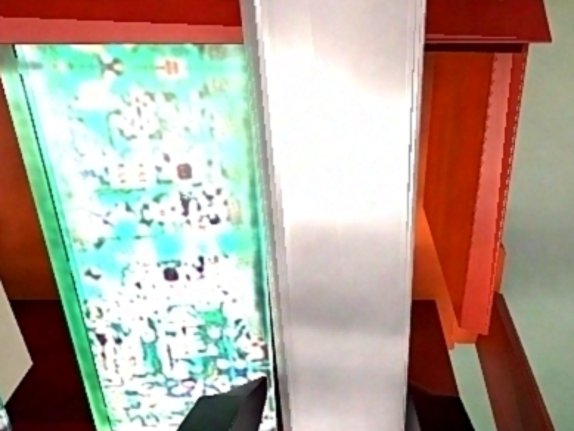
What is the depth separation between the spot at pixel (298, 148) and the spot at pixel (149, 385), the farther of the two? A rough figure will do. about 12 cm
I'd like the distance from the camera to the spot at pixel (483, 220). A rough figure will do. about 19 cm
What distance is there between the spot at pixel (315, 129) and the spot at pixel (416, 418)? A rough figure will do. about 7 cm
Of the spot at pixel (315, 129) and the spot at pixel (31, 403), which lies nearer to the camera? the spot at pixel (315, 129)
